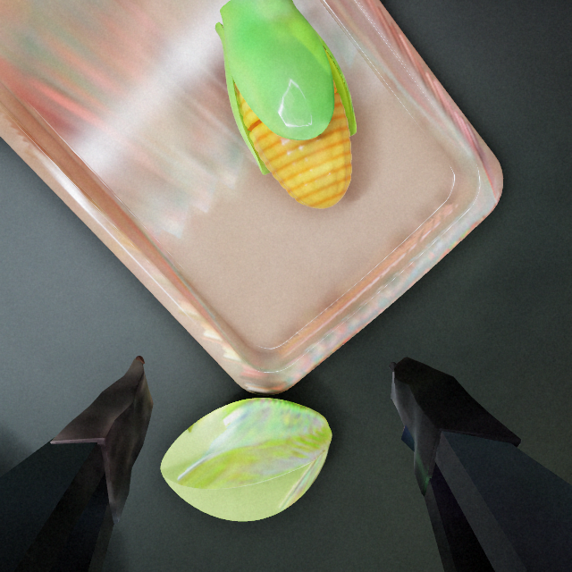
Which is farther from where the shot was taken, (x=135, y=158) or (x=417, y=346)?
(x=417, y=346)

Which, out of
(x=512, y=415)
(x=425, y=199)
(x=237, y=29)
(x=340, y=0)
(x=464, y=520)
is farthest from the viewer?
(x=512, y=415)

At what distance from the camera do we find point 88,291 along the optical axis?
0.222m

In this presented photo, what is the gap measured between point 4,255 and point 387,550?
0.749 feet

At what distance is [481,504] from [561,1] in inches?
9.13

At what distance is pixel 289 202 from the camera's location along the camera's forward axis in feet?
0.728

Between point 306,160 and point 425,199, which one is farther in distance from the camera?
point 425,199

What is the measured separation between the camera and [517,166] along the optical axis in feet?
0.757

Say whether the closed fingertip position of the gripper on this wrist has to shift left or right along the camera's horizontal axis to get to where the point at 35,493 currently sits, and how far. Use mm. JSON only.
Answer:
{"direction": "left", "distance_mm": 36}

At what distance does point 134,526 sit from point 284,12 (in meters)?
0.230

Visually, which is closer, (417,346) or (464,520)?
(464,520)

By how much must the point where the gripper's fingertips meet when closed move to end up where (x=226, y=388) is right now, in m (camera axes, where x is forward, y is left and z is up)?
(0.113, 0.024, -0.027)

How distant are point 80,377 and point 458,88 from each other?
0.212m

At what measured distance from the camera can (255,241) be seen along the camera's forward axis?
223 mm

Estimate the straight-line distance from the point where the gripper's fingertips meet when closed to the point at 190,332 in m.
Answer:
0.103

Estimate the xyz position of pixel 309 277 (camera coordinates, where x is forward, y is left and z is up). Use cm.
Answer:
(22.8, -1.1, 0.4)

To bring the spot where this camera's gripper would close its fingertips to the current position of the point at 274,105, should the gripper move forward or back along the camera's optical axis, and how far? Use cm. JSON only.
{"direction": "forward", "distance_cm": 5.0}

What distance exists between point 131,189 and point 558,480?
7.39 inches

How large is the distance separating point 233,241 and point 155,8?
3.92 inches

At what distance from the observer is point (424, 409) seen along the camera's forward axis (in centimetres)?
10.0

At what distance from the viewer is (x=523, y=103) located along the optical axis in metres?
0.227

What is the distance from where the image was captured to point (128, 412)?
0.102 metres

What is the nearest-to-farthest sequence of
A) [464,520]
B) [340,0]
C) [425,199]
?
1. [464,520]
2. [340,0]
3. [425,199]

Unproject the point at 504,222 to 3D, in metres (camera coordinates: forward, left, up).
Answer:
(0.234, -0.101, 0.029)

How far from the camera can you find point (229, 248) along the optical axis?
22.3 cm

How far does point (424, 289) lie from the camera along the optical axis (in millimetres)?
235

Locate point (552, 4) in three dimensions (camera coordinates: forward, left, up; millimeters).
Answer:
(221, -117, 123)
